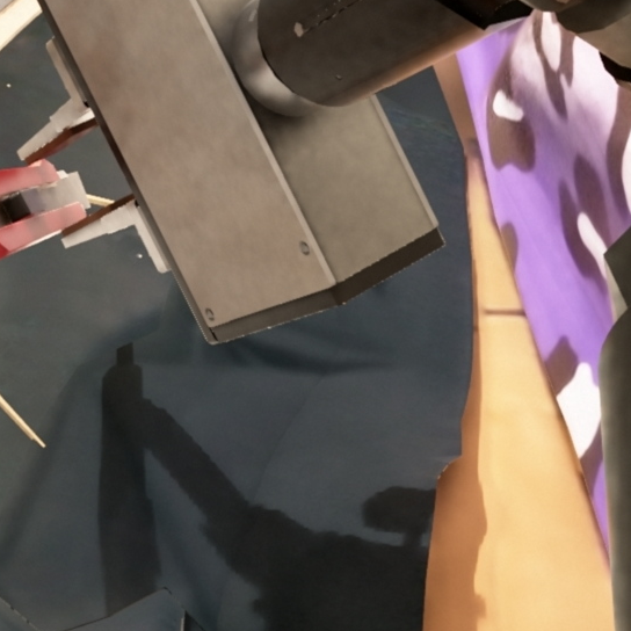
Q: Give me the range from the camera to the point at column 110, row 527. Answer in cm. Format: JSON
A: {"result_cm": 58.6}
Q: Give me the range from the camera to the point at column 208, row 522. Answer in cm. Format: JSON
A: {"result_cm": 60.2}
Q: Give me the range from the camera to the point at column 269, row 72. Answer in cm. Format: JSON
A: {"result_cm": 44.7}
